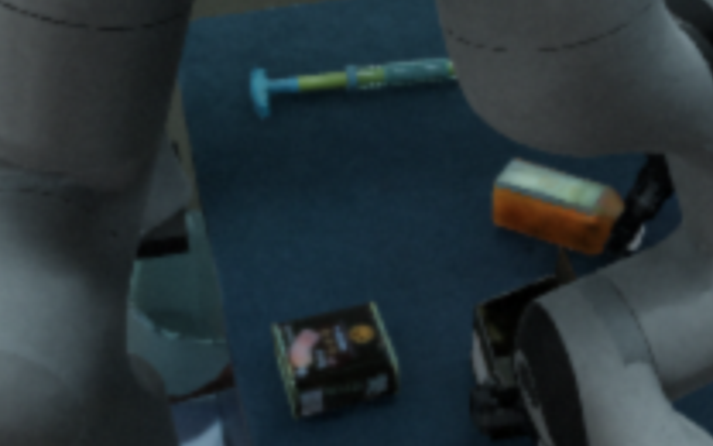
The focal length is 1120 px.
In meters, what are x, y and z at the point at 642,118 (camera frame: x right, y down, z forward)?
(0.143, -0.052, 0.548)

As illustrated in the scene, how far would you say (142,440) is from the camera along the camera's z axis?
0.71 meters

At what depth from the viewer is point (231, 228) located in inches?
48.54

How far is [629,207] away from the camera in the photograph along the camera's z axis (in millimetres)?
1039

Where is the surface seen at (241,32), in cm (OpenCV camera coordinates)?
(-15.0, -25.6, 155.5)

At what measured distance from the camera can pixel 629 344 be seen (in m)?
0.66

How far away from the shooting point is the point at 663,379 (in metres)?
0.67

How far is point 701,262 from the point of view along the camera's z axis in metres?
0.68

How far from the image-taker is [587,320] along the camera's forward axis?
2.183 ft

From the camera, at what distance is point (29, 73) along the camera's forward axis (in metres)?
0.52

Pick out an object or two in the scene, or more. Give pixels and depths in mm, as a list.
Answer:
- orange bottle (546, 204): 1147 mm
- black food can (341, 372): 992 mm
- yellow cyan tube (265, 84): 1409 mm
